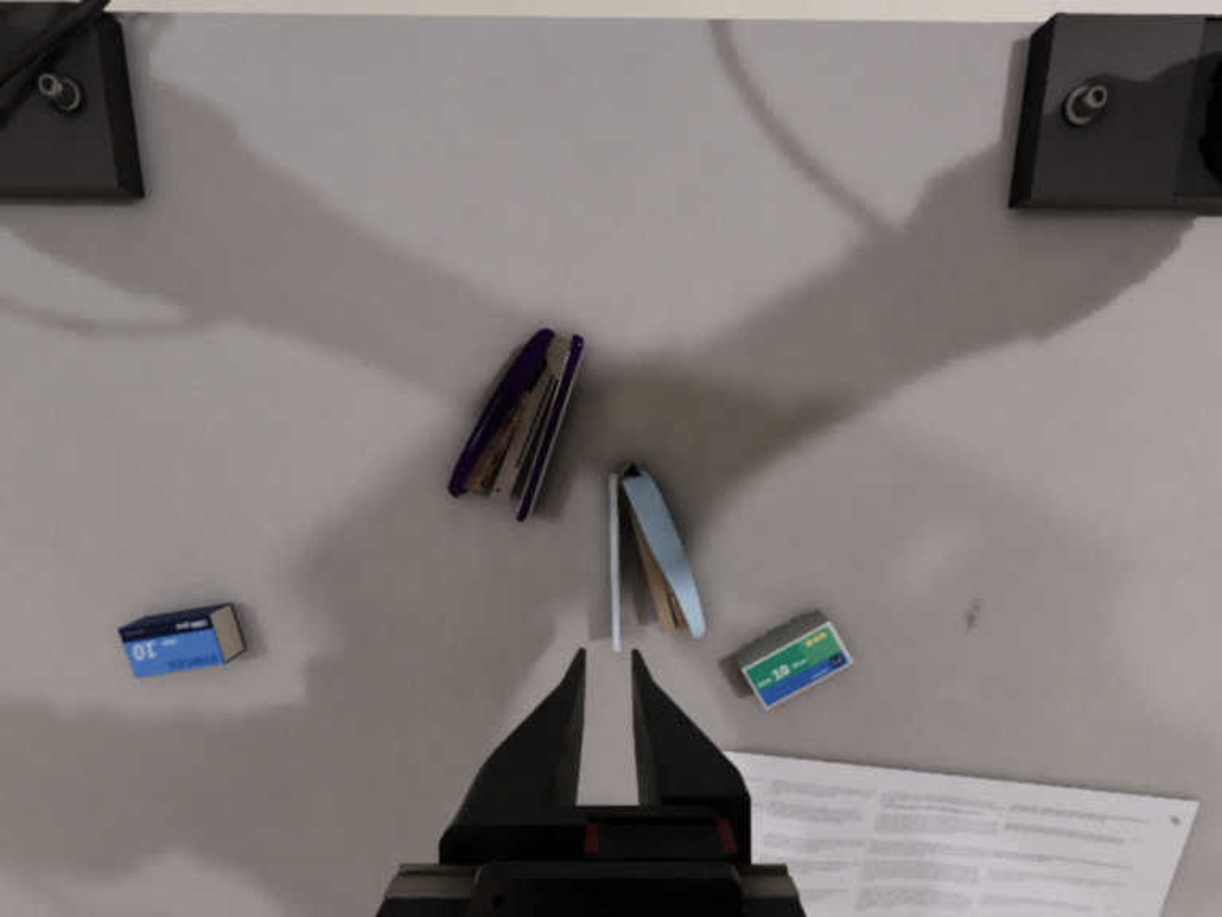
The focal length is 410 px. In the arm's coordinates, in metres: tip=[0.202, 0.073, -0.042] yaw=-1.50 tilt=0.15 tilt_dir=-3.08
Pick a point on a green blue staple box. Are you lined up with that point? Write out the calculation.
Green blue staple box: at (772, 667)
Where the gripper would land: (610, 614)
Offset right in the image ≈ 0.086 m
Offset up in the image ≈ -0.022 m
Image right, in the arm's axes = (cos(yaw), sin(yaw)) = (cos(-1.50), sin(-1.50)) = (0.071, -0.997)
Image up, in the arm's axes = (-sin(yaw), cos(yaw)) = (0.997, 0.071)
Move = offset right * image right + offset up * image up = 0.086 * (0.071, -0.997) + (-0.022) * (0.997, 0.071) = (-0.016, -0.087) m
Target = tip + move = (0.202, 0.073) + (-0.016, -0.087) = (0.186, -0.014) m
Distance to move = sqrt((-0.016)^2 + (-0.087)^2) = 0.088 m
Lined up (within 0.02 m)? 0.088 >= 0.02, so no
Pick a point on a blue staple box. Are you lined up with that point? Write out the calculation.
Blue staple box: at (223, 640)
Where the gripper would land: (610, 614)
Offset right in the image ≈ -0.204 m
Offset up in the image ≈ -0.010 m
Image right, in the arm's axes = (cos(yaw), sin(yaw)) = (cos(-1.50), sin(-1.50)) = (0.071, -0.997)
Image up, in the arm's axes = (-sin(yaw), cos(yaw)) = (0.997, 0.071)
Move = offset right * image right + offset up * image up = -0.204 * (0.071, -0.997) + (-0.010) * (0.997, 0.071) = (-0.024, 0.203) m
Target = tip + move = (0.202, 0.073) + (-0.024, 0.203) = (0.178, 0.276) m
Distance to move = sqrt((-0.024)^2 + 0.203^2) = 0.204 m
Lined up (within 0.02 m)? 0.204 >= 0.02, so no
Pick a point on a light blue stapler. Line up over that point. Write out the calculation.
Light blue stapler: at (651, 526)
Where the gripper would land: (610, 614)
Offset right in the image ≈ 0.020 m
Offset up in the image ≈ 0.056 m
Image right, in the arm's axes = (cos(yaw), sin(yaw)) = (cos(-1.50), sin(-1.50)) = (0.071, -0.997)
Image up, in the arm's axes = (-sin(yaw), cos(yaw)) = (0.997, 0.071)
Move = offset right * image right + offset up * image up = 0.020 * (0.071, -0.997) + 0.056 * (0.997, 0.071) = (0.057, -0.016) m
Target = tip + move = (0.202, 0.073) + (0.057, -0.016) = (0.259, 0.057) m
Distance to move = sqrt(0.057^2 + (-0.016)^2) = 0.059 m
Lined up before the move (within 0.02 m)? 0.059 >= 0.02, so no
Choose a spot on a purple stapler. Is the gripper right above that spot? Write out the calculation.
Purple stapler: at (537, 373)
Where the gripper would land: (610, 614)
Offset right in the image ≈ -0.034 m
Offset up in the image ≈ 0.129 m
Image right, in the arm's axes = (cos(yaw), sin(yaw)) = (cos(-1.50), sin(-1.50)) = (0.071, -0.997)
Image up, in the arm's axes = (-sin(yaw), cos(yaw)) = (0.997, 0.071)
Move = offset right * image right + offset up * image up = -0.034 * (0.071, -0.997) + 0.129 * (0.997, 0.071) = (0.126, 0.043) m
Target = tip + move = (0.202, 0.073) + (0.126, 0.043) = (0.328, 0.116) m
Distance to move = sqrt(0.126^2 + 0.043^2) = 0.133 m
Lined up (within 0.02 m)? 0.133 >= 0.02, so no
